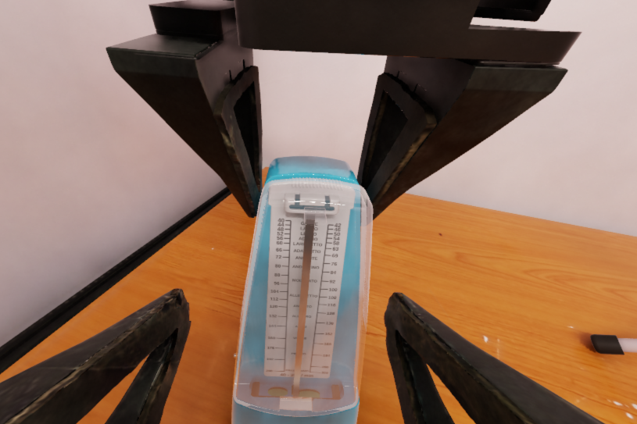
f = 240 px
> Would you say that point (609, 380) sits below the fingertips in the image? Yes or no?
yes
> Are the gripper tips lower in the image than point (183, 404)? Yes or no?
no
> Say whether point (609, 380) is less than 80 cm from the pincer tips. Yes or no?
yes
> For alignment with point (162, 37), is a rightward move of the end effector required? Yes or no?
no
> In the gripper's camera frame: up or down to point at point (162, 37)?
up
